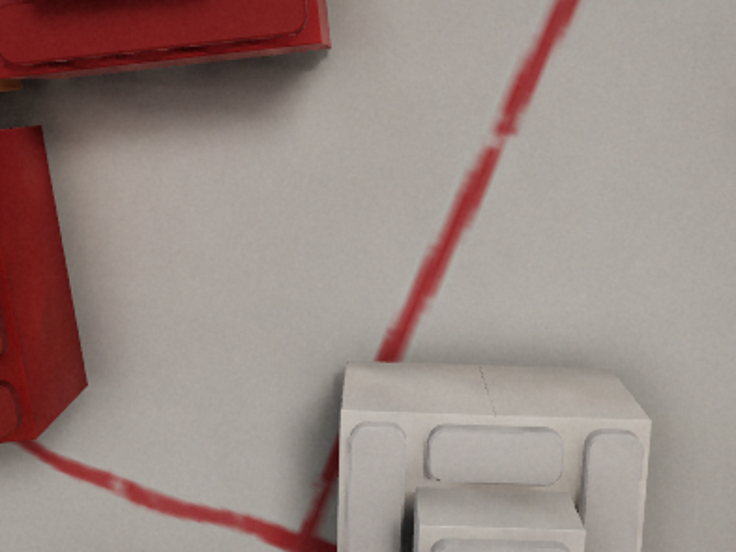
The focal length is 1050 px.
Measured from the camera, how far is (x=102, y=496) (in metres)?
0.13

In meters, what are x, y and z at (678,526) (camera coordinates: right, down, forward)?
(0.039, 0.031, 0.130)

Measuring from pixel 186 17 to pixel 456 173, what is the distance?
3.8 centimetres

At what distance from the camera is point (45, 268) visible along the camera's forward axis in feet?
0.38

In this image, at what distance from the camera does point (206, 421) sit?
129 millimetres

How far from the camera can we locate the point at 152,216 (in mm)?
124

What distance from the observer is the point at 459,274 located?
0.12 meters

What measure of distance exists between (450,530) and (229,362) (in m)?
0.04

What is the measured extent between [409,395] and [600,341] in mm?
27

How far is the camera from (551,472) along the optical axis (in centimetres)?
10.6

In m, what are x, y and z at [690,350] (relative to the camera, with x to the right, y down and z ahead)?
(0.039, 0.009, 0.126)

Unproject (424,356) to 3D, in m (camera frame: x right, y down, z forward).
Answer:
(0.007, 0.010, 0.127)

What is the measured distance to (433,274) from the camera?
4.91 inches

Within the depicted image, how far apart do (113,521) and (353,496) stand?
0.130ft

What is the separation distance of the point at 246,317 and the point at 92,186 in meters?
0.02

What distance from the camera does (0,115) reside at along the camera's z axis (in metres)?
0.12

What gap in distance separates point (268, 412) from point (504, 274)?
33 mm

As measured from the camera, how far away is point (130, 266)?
0.12m
